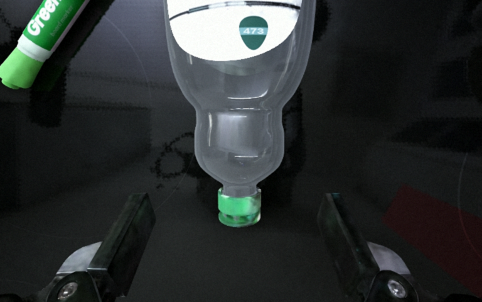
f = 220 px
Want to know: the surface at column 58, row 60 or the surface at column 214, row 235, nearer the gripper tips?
the surface at column 214, row 235

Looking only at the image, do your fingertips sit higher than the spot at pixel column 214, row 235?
yep

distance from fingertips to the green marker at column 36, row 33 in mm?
165 mm

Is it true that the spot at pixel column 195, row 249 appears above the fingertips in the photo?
nope

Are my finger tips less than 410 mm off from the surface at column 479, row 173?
yep

